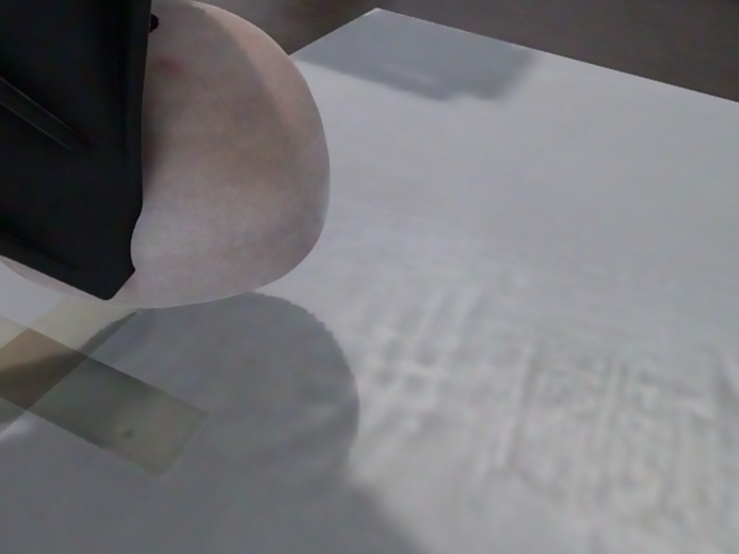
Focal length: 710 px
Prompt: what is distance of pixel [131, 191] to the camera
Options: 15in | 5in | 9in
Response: 5in

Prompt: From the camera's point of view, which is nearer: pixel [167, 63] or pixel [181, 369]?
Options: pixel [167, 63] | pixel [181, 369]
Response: pixel [167, 63]

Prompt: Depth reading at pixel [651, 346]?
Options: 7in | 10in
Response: 10in

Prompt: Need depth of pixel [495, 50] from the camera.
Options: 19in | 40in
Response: 19in

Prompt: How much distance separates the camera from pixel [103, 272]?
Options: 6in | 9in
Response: 6in

